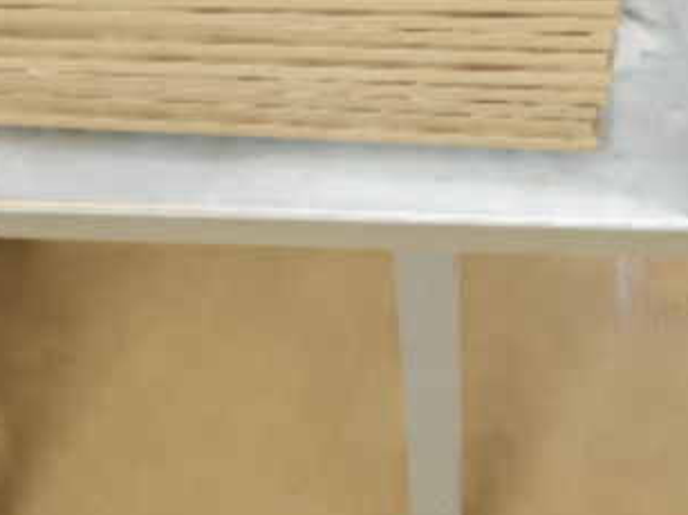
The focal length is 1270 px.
distance camera point (106,332)
(A) 0.8 meters (B) 0.4 meters (C) 0.2 meters (D) 1.6 meters
Answer: (D) 1.6 meters
Say how far point (592,500) is from point (314,462).
(A) 0.5 meters (B) 0.8 meters (C) 0.3 meters
Answer: (C) 0.3 meters
Camera distance of point (498,110)?
(A) 0.7 meters (B) 0.4 meters
Answer: (A) 0.7 meters
Judging from the image, how far is point (671,404) from point (106,332)?
(A) 1.3 meters (B) 4.7 meters (C) 2.5 meters (D) 0.7 meters
Answer: (D) 0.7 meters
Has point (671,404) got more than 1 meter of space between it and the camera?
(A) Yes (B) No
Answer: (A) Yes
I'd like the distance from the camera to point (592,500).
(A) 1.4 meters (B) 0.8 meters
Answer: (A) 1.4 meters
Point (420,180) closer than point (543,386)?
(A) No (B) Yes
Answer: (B) Yes
Estimate how far from the lens point (314,462) is.
(A) 1.4 meters (B) 0.8 meters
Answer: (A) 1.4 meters
